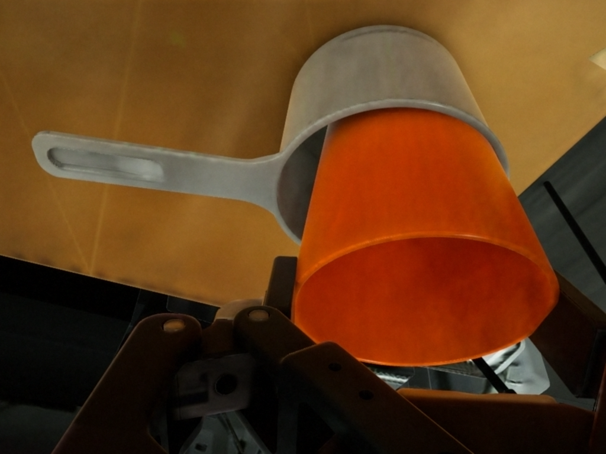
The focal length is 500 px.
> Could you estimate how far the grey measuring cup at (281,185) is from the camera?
19.6 centimeters
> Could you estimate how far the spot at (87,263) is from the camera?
32.4 centimeters
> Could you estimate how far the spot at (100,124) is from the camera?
23.8 centimeters
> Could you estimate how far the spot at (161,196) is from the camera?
27.4 centimeters
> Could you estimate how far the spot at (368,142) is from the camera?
15.2 centimeters
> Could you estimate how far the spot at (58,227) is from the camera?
29.6 centimeters
